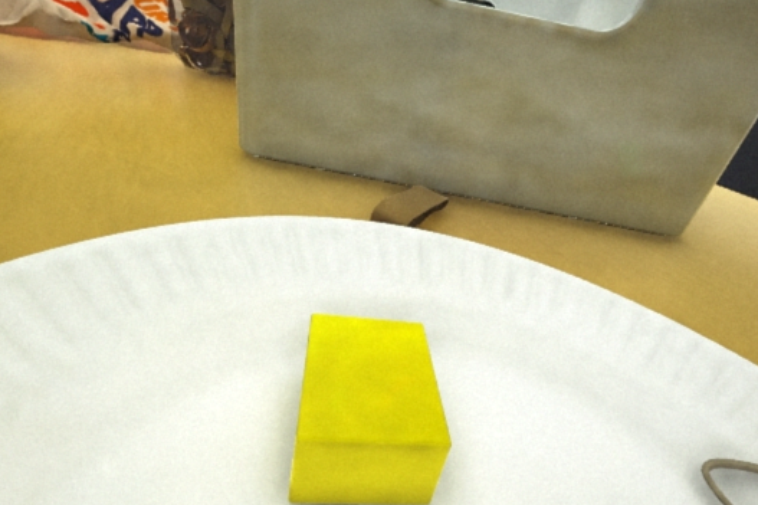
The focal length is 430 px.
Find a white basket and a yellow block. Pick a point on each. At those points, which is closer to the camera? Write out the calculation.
White basket: pixel (645, 55), depth ~ 19.8 cm
Yellow block: pixel (384, 458), depth ~ 7.1 cm
Compare the depths: 7.1 < 19.8
Closer to the camera: yellow block
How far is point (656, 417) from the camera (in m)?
0.106
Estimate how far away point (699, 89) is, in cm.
20.4
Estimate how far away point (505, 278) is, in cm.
13.8
